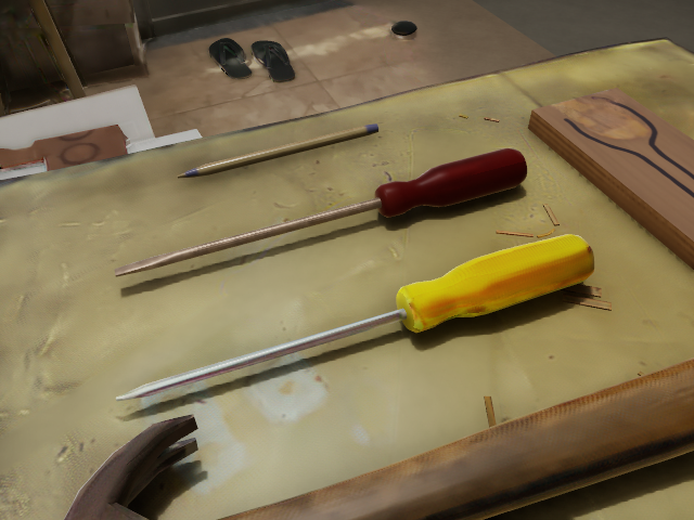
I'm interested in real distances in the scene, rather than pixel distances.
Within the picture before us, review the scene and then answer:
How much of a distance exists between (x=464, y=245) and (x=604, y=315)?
83 millimetres

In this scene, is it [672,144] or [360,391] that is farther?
[672,144]

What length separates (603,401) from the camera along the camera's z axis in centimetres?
25.4

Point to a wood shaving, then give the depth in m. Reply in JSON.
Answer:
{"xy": [566, 299], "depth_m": 0.327}

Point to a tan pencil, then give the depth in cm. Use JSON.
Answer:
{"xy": [350, 135], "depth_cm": 42.6}

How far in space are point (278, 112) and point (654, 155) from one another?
1.464 metres

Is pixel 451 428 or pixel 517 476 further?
pixel 451 428

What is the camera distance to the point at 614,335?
1.023 feet

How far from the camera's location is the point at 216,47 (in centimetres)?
201.2

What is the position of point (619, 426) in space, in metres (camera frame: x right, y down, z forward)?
(0.106, 0.065, 0.245)

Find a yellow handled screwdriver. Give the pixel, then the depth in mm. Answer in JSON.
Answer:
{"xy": [504, 269], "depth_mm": 305}

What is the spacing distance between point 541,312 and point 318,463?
0.139 meters

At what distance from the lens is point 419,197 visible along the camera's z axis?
36.5cm

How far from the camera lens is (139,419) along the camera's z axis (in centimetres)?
27.9

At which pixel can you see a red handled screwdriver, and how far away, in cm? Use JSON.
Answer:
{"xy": [482, 181], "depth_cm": 37.1}

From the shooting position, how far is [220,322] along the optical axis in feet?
1.046

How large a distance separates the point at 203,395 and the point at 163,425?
0.047 metres

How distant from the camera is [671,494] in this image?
254 millimetres

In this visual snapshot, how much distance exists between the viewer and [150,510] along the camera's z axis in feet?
0.821

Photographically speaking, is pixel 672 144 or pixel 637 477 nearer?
pixel 637 477

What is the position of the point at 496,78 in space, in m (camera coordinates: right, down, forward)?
(0.116, -0.142, 0.493)

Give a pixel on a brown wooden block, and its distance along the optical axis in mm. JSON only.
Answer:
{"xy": [624, 145], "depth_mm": 399}
